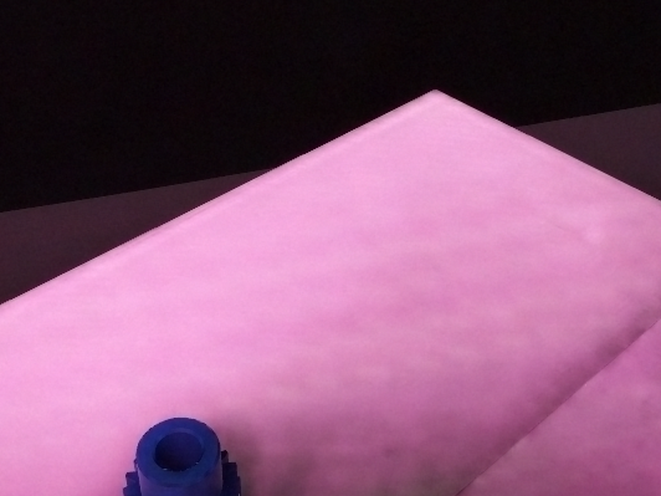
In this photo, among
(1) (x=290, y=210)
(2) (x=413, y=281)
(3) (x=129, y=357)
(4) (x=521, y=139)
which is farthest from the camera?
(4) (x=521, y=139)

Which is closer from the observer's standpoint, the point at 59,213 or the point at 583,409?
the point at 583,409

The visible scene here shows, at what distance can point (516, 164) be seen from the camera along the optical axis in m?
0.266

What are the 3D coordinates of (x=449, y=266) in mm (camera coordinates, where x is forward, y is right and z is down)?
(229, 30, 5)

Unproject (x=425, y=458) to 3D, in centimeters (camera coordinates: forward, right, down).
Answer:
(18.3, 1.9, 4.3)

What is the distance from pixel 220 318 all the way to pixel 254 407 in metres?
0.028

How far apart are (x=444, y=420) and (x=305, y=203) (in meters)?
0.081

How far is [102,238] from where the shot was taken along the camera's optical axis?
0.242m

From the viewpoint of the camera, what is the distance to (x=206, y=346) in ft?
0.669

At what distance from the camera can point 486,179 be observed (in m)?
0.259

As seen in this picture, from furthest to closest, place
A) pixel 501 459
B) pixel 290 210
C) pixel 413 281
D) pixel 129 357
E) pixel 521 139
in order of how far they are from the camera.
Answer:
pixel 521 139
pixel 290 210
pixel 413 281
pixel 129 357
pixel 501 459

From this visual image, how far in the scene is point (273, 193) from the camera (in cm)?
25.0

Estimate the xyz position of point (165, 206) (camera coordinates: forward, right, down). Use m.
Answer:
(0.254, -0.048, -0.012)

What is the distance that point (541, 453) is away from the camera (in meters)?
0.169

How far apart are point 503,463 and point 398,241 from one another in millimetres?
81

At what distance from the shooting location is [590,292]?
0.224 meters

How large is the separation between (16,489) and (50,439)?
0.042ft

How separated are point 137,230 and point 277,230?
41mm

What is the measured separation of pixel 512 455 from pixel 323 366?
0.049 meters

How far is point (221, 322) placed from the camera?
210 millimetres

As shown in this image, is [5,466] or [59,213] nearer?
[5,466]

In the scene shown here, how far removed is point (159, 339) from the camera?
0.672 feet

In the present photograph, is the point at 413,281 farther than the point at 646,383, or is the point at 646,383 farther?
the point at 413,281
